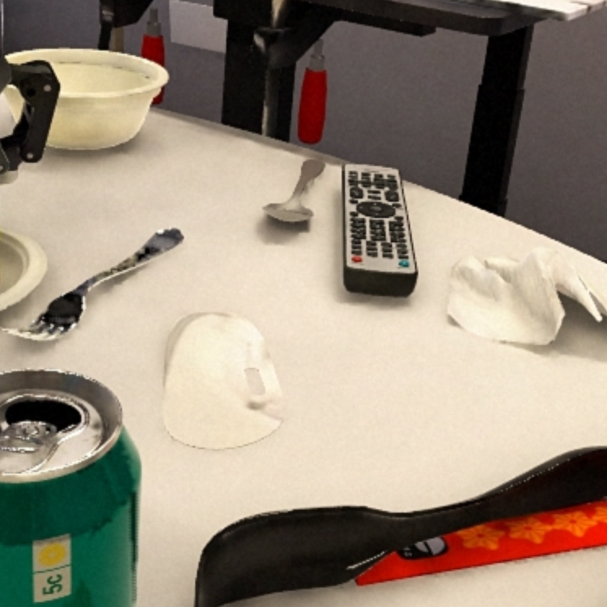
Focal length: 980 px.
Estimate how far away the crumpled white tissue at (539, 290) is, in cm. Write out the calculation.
Actual size ≈ 6.2 cm
Edge pixels: (539, 247), (539, 344)
Apparent size = 344 - 247 = 97 px
Depth = focal length × actual size / apparent size = 980 × 6.2 / 97 = 62.6 cm
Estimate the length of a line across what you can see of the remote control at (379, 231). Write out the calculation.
Actual size ≈ 5.0 cm
Edge pixels: (341, 231), (409, 231)
Apparent size = 409 - 341 = 68 px
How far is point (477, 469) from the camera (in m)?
0.482
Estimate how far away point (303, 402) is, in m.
0.521
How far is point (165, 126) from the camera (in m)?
0.937
